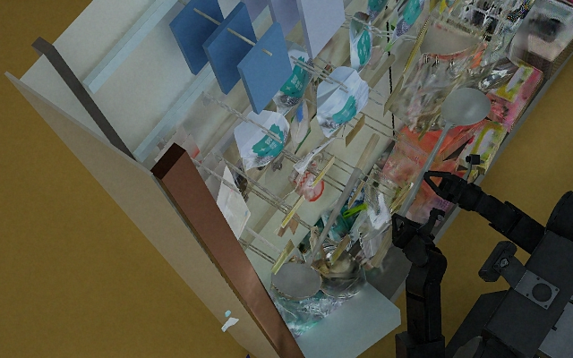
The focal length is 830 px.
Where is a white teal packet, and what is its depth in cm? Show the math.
Pixel: (328, 116)
Edges: (317, 118), (360, 78)
Size in pixels = sqrt((360 - 317)^2 + (118 - 78)^2) = 59 px
Real size: about 12.6 cm
Depth = focal length * real size / size in pixels = 830 * 12.6 / 59 = 177.3 cm
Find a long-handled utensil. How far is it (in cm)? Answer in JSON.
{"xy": [466, 105], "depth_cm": 208.5}
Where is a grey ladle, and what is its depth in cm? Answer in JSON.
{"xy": [303, 286], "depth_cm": 209.4}
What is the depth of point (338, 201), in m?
2.17
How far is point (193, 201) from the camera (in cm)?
135.6
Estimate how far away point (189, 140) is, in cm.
169.3
